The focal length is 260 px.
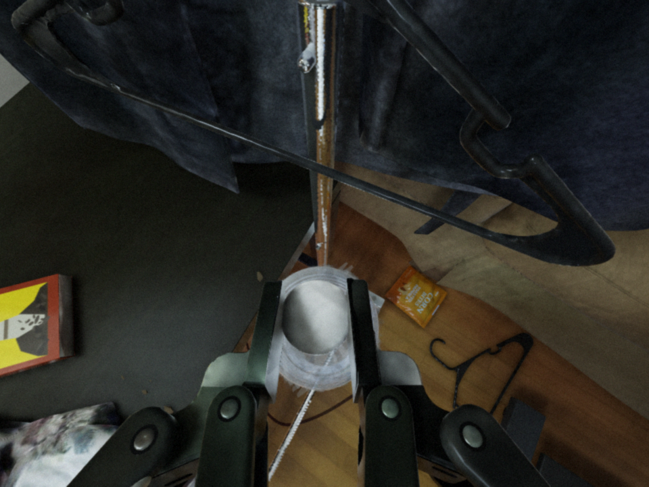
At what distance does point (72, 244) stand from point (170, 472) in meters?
0.450

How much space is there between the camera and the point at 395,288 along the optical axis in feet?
2.620

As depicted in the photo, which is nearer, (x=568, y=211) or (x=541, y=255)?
(x=568, y=211)

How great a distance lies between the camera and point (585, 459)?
68.6 centimetres

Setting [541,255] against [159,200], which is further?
[159,200]

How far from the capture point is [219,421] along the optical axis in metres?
0.064

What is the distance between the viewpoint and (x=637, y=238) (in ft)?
1.250

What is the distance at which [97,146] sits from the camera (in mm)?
421

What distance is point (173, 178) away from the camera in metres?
0.406

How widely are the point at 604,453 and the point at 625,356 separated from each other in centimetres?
34.6

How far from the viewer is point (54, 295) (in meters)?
0.334

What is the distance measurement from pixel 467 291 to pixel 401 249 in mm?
227

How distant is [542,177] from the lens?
0.386 feet

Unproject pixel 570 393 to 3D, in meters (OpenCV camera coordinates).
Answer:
(0.692, 0.420, 0.731)

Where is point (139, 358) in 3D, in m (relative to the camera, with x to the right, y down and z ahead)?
(-0.233, 0.144, 0.333)

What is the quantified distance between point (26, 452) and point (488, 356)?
0.930 meters

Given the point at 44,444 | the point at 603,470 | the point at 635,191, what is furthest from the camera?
the point at 603,470

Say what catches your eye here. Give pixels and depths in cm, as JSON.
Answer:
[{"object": "clothes rack", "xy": [323, 74], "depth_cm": 14.3}, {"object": "yellow book", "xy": [14, 325], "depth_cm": 32.3}, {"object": "hanger", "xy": [586, 244], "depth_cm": 15.1}]
